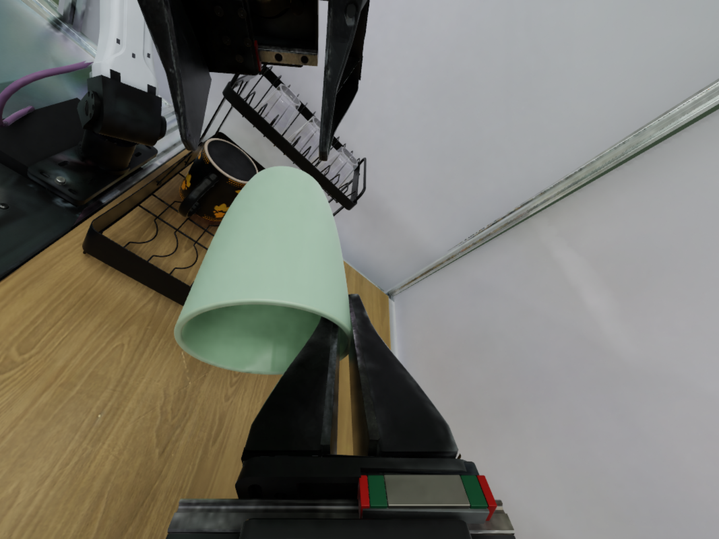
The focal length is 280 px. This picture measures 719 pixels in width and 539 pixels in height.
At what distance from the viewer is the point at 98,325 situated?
33.8 centimetres

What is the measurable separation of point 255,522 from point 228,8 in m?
0.26

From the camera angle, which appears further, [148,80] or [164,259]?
[164,259]

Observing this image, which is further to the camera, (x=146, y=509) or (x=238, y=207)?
(x=146, y=509)

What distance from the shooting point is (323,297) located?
11.0cm

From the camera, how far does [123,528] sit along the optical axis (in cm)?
27.4

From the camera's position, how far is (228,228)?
0.410 ft

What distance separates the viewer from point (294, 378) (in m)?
0.09

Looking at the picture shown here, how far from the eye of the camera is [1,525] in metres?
0.22

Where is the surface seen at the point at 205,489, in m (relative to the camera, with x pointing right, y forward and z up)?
(-0.196, 0.342, -0.277)

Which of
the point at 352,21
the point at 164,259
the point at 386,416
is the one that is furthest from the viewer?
the point at 164,259

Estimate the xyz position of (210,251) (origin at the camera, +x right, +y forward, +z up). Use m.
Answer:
(-0.067, 0.121, 0.008)

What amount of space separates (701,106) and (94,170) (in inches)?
43.34

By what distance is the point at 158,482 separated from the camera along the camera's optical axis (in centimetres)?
31.1

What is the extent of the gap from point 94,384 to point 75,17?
74.0 cm

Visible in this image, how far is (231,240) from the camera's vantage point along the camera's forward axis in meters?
0.12

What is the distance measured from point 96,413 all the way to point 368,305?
0.64 meters
